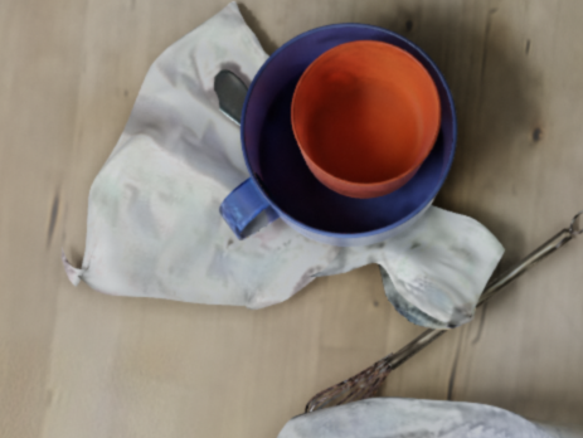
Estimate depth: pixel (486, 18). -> 208 cm.
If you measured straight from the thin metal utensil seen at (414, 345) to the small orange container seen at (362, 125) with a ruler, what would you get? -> About 11 cm apart.
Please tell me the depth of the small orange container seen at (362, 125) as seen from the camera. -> I'd estimate 207 cm.
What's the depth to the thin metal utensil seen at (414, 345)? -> Somewhere near 207 cm.
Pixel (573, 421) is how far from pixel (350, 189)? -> Around 16 cm, point to point.
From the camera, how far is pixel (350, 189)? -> I'd estimate 204 cm.
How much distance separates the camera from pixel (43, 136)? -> Somewhere near 209 cm.
